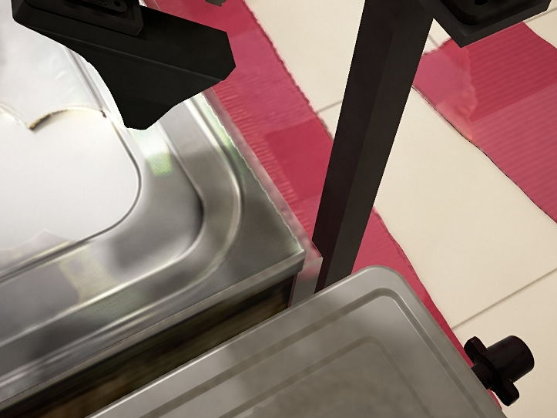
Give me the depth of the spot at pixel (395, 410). It's 18.3 inches away.
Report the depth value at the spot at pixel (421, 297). Estimated at 56.2 inches.
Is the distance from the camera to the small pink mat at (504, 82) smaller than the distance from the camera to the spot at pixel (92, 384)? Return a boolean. False
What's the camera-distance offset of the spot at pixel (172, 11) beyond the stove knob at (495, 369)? Around 47.3 inches deeper.
